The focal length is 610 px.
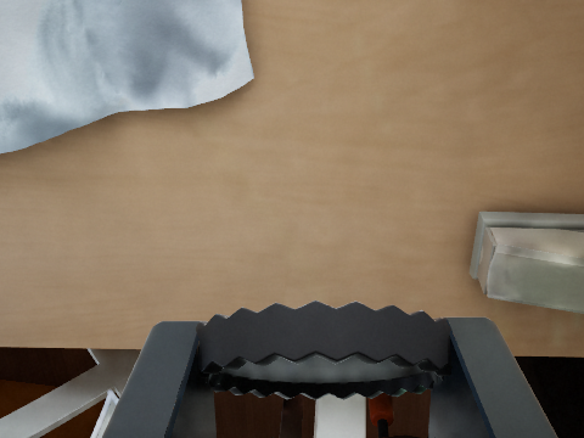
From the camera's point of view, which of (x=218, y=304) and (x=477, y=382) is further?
(x=218, y=304)

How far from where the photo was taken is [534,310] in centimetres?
33.3

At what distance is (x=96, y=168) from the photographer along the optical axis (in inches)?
12.16

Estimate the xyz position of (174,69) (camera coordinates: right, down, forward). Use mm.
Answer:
(-52, -66, 273)

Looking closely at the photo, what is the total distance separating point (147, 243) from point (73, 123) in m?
0.080

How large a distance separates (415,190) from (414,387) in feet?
0.746

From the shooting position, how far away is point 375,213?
1.019 ft

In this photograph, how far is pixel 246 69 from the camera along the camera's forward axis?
27.5 cm

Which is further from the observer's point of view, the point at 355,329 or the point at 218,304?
the point at 218,304

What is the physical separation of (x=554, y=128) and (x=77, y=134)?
0.226 metres

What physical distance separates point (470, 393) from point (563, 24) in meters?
0.243

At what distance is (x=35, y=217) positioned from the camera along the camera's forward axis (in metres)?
0.326

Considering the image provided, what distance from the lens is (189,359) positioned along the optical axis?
0.220 ft

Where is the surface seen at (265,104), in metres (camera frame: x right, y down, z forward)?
(-0.012, -0.053, 0.286)

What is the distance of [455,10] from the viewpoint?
0.851 ft

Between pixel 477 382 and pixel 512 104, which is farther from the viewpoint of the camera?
pixel 512 104

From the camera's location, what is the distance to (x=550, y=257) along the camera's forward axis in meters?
0.276

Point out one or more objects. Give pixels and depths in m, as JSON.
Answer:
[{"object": "dark game disc", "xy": [248, 358], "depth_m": 0.063}]
